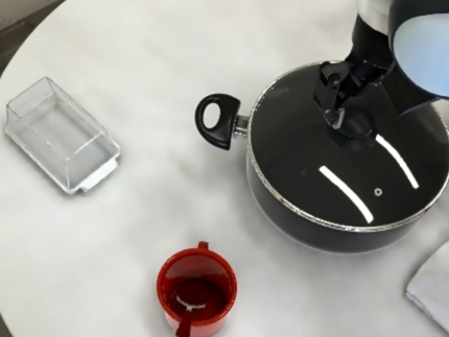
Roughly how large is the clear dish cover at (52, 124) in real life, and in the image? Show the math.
Real span ≈ 15.2 cm
Opposite edges: (21, 93), (97, 169)
Span in the image = √((97 − 21)² + (169 − 93)²) = 107 px
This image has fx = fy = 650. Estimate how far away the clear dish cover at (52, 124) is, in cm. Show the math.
Distance from the camera = focal length × real span ÷ span in the image = 650 × 15.2 ÷ 107 = 92.3 cm
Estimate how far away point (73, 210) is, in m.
0.892
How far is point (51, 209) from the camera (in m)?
0.895
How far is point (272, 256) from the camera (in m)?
0.838
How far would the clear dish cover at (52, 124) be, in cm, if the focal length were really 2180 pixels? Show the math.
Distance from the camera = focal length × real span ÷ span in the image = 2180 × 15.2 ÷ 107 = 309.7 cm
